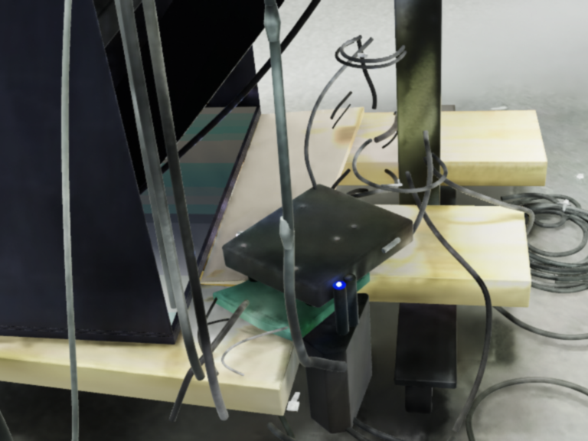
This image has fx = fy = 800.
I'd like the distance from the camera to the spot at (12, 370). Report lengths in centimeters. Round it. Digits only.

83

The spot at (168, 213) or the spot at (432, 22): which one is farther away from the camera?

spot at (432, 22)

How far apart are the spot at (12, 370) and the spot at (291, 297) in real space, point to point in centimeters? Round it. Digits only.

36

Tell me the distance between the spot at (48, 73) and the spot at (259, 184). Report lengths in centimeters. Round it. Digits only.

43

